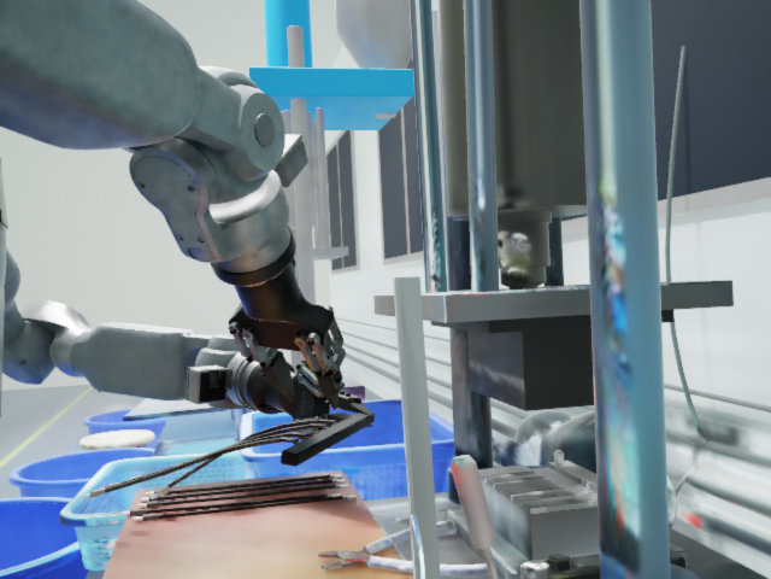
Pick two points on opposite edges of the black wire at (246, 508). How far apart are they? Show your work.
True size ≈ 23.1 cm
Endpoints: (132, 519), (341, 499)
Size in pixels = √((341 − 132)² + (519 − 499)²) = 210 px
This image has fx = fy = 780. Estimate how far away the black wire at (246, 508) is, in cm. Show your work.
Distance = focal length × true size ÷ size in pixels = 780 × 23.1 ÷ 210 = 85.8 cm
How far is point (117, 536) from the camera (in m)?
1.035
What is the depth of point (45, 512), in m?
1.551
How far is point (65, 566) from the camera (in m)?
1.251
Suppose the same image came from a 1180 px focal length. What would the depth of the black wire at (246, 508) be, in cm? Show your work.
Distance = focal length × true size ÷ size in pixels = 1180 × 23.1 ÷ 210 = 129.8 cm
